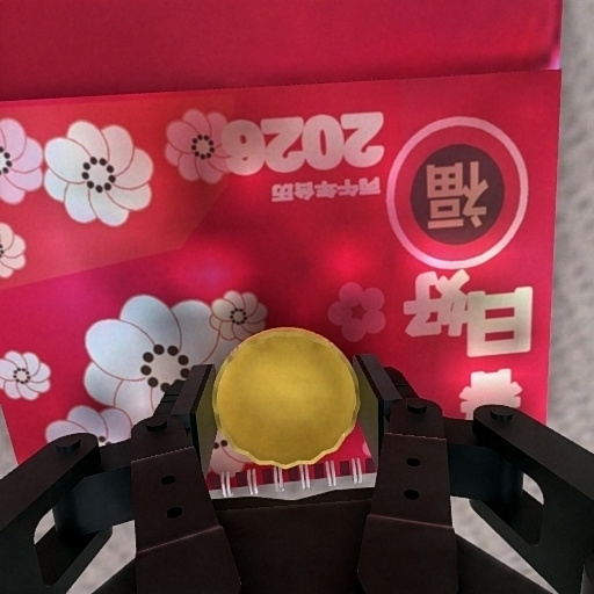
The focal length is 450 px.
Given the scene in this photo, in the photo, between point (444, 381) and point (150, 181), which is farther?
point (444, 381)

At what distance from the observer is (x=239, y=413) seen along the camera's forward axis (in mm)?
156

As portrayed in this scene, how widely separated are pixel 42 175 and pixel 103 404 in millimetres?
84

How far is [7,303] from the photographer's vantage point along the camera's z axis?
159 millimetres

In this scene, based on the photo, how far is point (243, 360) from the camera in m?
0.15

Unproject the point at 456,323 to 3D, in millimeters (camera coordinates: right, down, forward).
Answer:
(60, 10, 170)

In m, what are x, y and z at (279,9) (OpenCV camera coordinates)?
(-0.006, -0.093, 0.146)

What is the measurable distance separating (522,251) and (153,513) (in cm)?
14.9

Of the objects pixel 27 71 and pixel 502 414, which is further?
pixel 27 71

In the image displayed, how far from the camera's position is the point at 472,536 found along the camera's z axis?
0.21 metres

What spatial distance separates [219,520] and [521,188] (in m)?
0.14

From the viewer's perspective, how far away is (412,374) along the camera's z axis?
174 mm

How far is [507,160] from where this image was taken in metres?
0.16

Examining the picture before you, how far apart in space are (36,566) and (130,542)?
0.439 ft

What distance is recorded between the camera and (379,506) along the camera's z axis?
71mm

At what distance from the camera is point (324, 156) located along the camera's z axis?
15.3 cm

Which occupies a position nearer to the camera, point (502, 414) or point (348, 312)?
point (502, 414)
